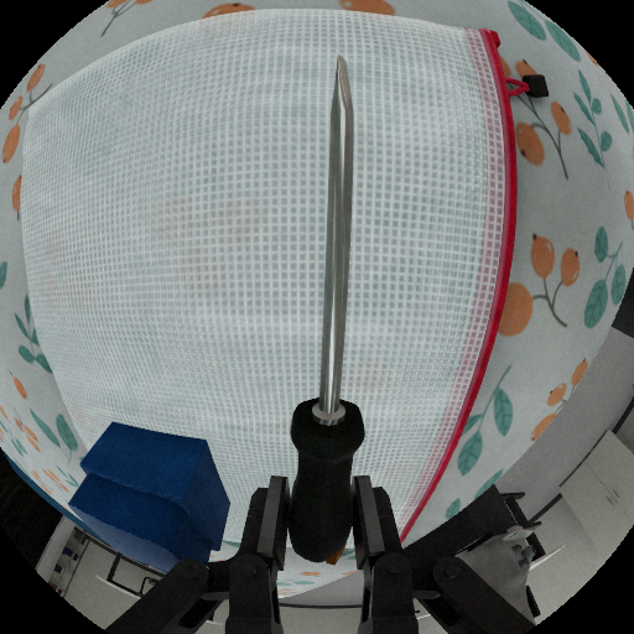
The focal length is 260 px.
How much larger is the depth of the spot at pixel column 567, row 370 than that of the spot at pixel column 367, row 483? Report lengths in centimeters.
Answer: 2.8 cm.
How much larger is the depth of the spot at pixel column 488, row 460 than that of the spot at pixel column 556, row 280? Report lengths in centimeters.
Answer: 4.2 cm.
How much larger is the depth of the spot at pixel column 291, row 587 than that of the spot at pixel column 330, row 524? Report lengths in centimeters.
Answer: 16.7 cm.
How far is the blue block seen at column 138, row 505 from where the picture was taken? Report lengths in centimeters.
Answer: 6.8 cm.
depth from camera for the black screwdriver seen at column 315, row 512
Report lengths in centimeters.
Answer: 7.5 cm.
